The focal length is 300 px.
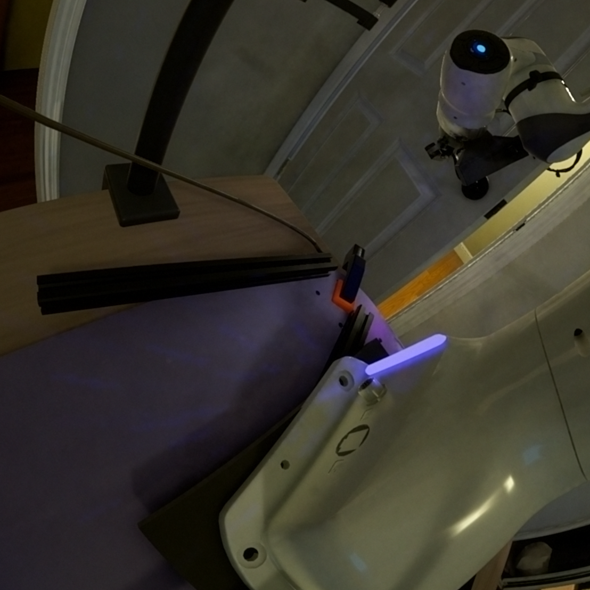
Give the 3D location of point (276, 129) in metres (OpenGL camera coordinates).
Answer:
(-0.078, 0.693, -1.117)

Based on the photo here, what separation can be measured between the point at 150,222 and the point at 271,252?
0.12 metres

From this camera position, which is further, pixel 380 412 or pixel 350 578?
pixel 380 412

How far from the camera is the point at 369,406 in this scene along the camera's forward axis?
0.17m

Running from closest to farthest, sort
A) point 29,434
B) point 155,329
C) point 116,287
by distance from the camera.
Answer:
point 29,434 < point 116,287 < point 155,329

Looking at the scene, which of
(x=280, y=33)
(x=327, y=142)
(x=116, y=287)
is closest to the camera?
(x=116, y=287)

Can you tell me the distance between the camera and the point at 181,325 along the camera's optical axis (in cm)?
20.5

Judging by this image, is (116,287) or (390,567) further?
(116,287)

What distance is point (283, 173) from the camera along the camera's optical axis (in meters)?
1.28

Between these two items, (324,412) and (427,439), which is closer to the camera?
(427,439)

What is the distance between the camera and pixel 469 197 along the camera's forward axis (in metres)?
0.51

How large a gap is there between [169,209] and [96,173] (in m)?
0.83

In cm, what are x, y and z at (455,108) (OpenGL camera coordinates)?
(21.2, 24.2, -29.8)

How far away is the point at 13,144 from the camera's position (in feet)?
2.82

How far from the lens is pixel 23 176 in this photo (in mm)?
851

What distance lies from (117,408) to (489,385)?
0.20 meters

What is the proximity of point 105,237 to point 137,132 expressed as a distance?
0.79m

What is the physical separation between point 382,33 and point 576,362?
1216 mm

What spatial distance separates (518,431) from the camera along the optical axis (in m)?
0.10

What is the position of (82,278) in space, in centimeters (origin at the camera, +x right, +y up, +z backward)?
(-13.7, 0.9, -15.8)

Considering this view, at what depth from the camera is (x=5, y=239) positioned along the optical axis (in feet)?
0.49

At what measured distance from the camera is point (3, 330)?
0.422 ft

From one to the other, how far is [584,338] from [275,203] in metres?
0.34
